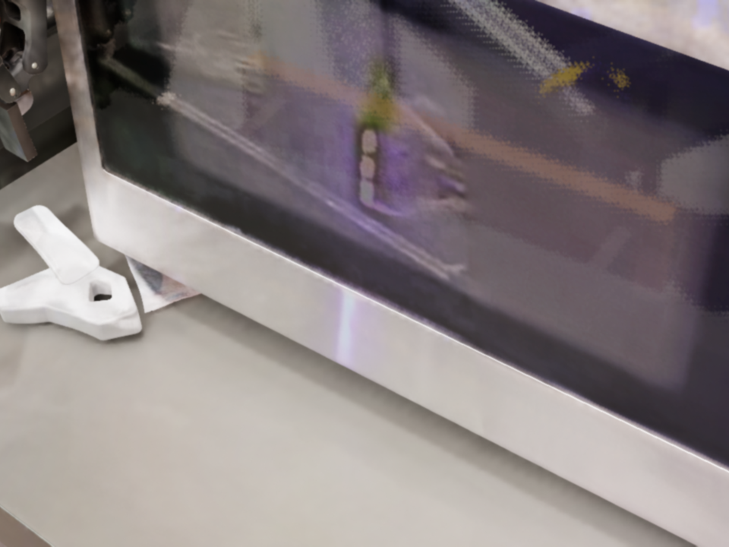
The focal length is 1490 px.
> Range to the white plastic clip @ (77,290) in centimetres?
82.3 cm.
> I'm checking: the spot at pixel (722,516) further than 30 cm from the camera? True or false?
True.
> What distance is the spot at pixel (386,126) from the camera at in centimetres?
64.3 cm.
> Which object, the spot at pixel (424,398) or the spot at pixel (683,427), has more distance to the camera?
The spot at pixel (424,398).
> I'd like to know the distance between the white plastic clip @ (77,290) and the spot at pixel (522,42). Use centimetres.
34.9 cm.
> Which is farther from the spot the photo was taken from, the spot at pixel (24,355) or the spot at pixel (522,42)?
The spot at pixel (24,355).
